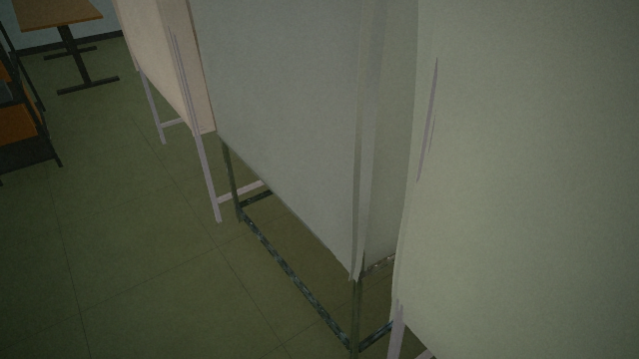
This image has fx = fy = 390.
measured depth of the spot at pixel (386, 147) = 1108 millimetres
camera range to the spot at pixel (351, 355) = 1756 millimetres
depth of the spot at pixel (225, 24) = 1446 millimetres
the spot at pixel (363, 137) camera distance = 1036 millimetres
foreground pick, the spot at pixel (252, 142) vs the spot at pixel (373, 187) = the spot at pixel (373, 187)
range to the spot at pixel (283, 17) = 1096 millimetres
